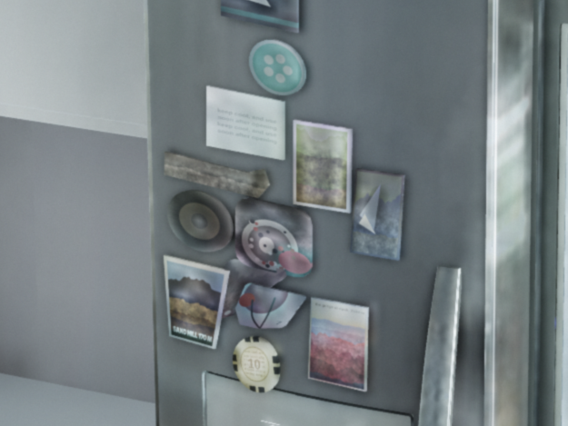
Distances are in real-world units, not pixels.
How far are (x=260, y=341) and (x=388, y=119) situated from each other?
0.961 ft

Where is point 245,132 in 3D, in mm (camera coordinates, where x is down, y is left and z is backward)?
(-81, 38, -2958)

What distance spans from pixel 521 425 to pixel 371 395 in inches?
6.15

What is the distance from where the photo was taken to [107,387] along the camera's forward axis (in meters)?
4.059

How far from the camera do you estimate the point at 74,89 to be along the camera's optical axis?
3.570 meters

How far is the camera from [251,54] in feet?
9.603

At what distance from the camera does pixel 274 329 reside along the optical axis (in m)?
3.004

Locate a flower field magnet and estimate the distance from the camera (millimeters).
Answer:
(349, 338), 2950 millimeters

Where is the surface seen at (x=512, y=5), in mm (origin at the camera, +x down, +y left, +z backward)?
(-198, -217, -2819)

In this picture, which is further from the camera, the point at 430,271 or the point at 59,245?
the point at 59,245

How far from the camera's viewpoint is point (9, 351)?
13.530 ft

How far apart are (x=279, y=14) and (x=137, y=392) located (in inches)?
48.82

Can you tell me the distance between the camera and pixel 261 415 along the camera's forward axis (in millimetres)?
3041

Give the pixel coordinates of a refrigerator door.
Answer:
[464, 103]

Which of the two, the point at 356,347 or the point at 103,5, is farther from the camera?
the point at 103,5

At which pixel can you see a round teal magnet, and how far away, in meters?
[271, 65], 2.917 meters

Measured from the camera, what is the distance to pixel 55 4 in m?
3.548

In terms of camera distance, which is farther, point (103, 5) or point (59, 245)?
point (59, 245)

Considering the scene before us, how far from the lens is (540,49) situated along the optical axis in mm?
2889

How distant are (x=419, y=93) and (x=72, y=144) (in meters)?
1.203
